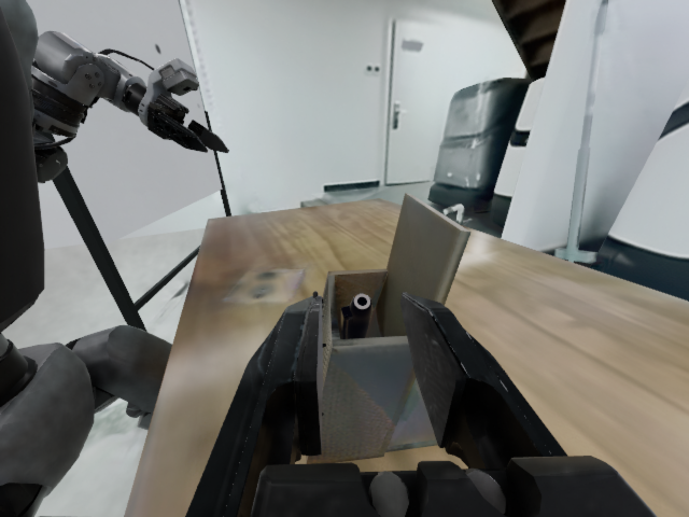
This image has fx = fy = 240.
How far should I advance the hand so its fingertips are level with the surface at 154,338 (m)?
0.213
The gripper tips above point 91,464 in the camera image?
Yes
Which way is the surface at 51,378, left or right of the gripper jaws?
left
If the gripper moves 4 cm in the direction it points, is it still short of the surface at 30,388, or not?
Yes
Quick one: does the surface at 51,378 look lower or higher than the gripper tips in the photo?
Lower
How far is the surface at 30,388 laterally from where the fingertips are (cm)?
27.7 to the left
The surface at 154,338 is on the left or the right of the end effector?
left
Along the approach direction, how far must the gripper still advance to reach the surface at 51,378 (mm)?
80
